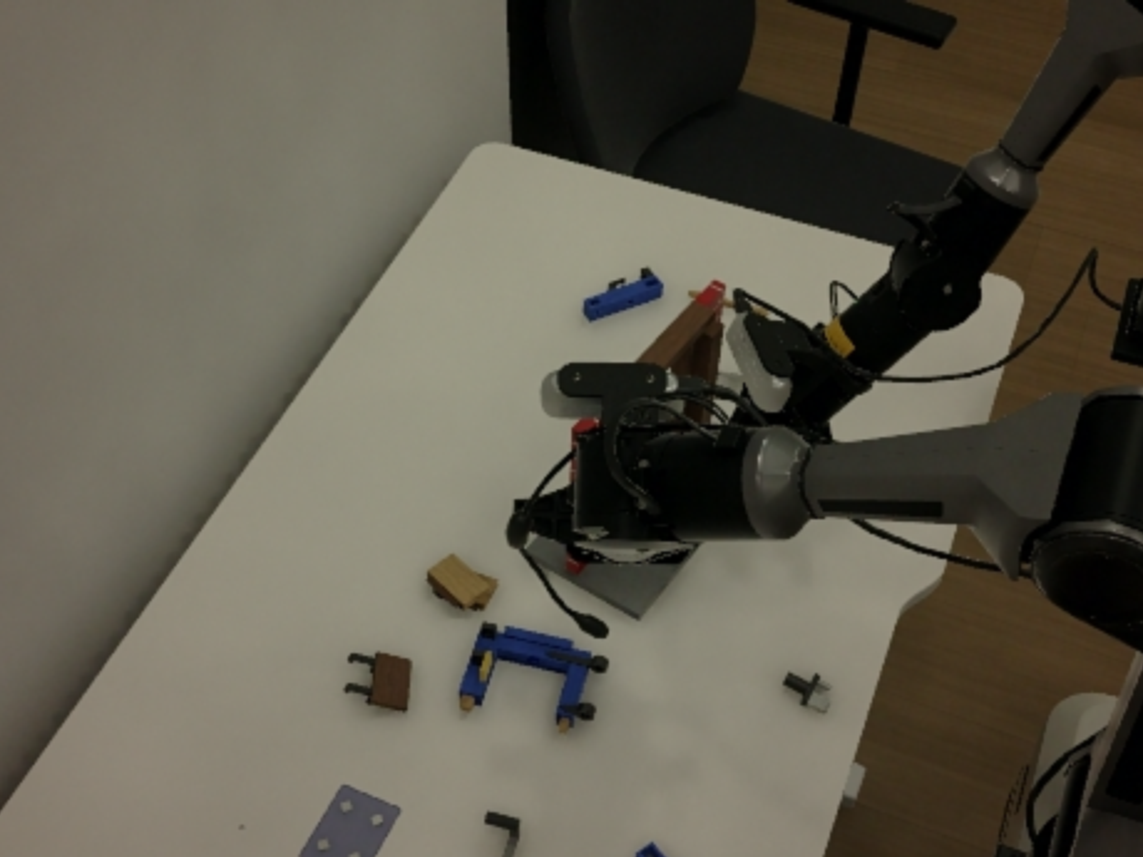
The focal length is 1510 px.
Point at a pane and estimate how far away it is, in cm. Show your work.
Location: (361, 816)
Endpoints: (321, 817), (380, 850)
Apparent span = sqrt((380 - 321)^2 + (850 - 817)^2) = 68 px
Physical span ≈ 5.2 cm
Distance from the camera = focal length * physical span / apparent span = 1510 * 5.2 / 68 = 115.5 cm
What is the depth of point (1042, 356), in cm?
251.3
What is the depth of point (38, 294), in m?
1.04
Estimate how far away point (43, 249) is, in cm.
103.4
